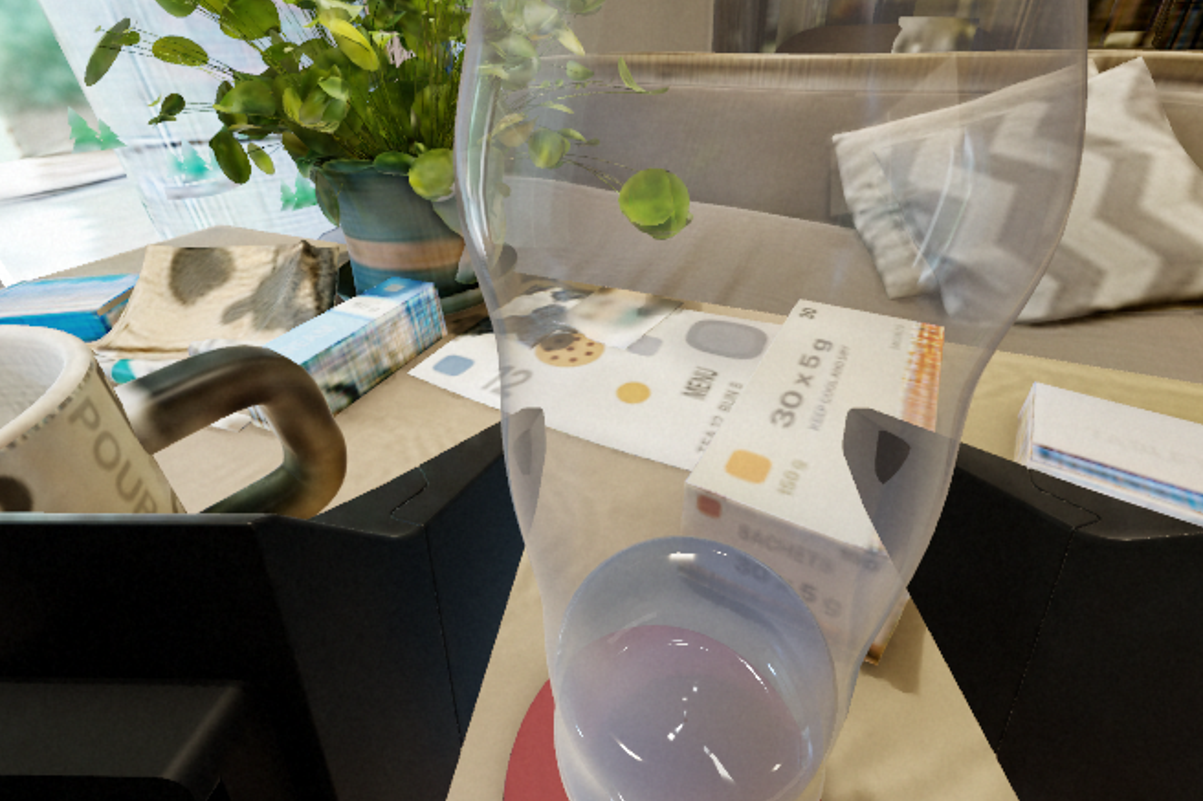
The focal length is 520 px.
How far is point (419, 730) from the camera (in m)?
0.060
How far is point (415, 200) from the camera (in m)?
0.371
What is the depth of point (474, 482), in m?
0.072
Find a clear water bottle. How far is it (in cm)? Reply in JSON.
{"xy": [728, 21], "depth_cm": 3.2}
